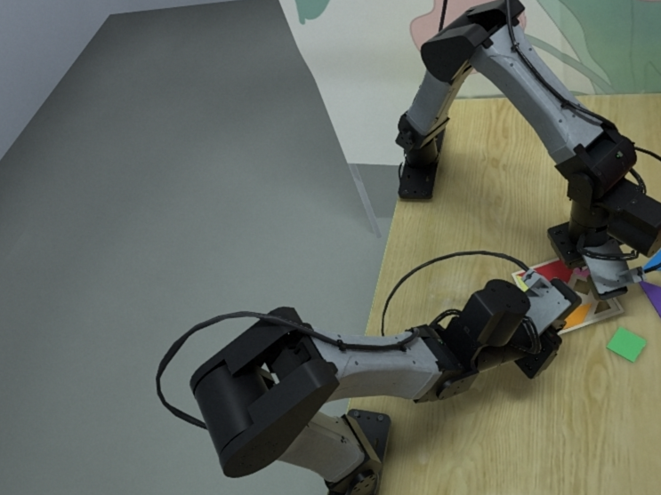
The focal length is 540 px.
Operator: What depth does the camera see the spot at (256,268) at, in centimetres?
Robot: Close to 204.7 centimetres.
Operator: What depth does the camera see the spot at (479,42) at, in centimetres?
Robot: Close to 63.9 centimetres.
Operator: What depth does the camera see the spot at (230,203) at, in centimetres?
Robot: Close to 227.6 centimetres.
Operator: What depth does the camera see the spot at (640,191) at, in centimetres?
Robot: Close to 67.0 centimetres.
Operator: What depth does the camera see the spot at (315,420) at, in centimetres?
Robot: Close to 58.0 centimetres.
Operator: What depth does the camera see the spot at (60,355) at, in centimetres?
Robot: Close to 208.8 centimetres.
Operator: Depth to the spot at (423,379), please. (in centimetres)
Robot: 58.2 centimetres or so.
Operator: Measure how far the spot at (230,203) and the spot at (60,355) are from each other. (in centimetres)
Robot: Close to 86.3 centimetres.
